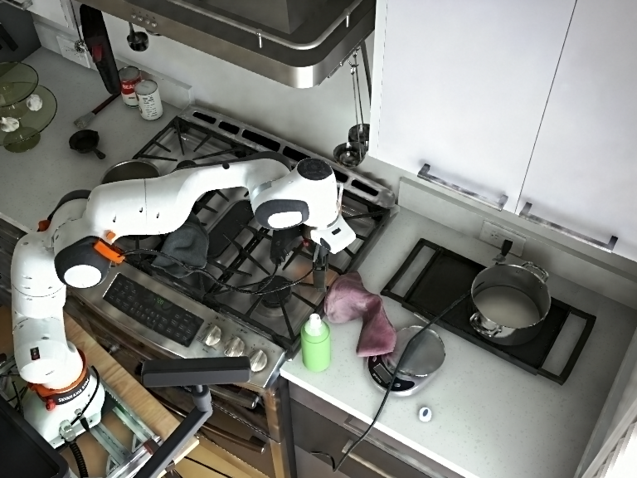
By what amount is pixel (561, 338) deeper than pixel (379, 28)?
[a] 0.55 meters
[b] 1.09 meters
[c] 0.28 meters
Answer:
[a] 0.55 meters
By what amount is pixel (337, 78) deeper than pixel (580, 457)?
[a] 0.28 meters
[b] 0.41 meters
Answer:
[a] 0.28 meters
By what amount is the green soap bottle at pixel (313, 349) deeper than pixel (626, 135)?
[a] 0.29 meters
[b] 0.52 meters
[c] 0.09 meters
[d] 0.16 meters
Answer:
[b] 0.52 meters
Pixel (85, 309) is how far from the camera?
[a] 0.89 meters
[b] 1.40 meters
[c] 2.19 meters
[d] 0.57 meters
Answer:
[c] 2.19 meters
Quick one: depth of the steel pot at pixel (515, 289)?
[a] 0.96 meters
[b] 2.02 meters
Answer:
[b] 2.02 meters
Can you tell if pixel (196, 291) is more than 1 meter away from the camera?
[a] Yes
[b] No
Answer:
[a] Yes
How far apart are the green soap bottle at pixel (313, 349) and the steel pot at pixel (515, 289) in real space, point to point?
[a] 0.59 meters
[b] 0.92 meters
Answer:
[a] 0.59 meters
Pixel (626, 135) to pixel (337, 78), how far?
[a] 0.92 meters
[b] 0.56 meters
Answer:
[a] 0.92 meters
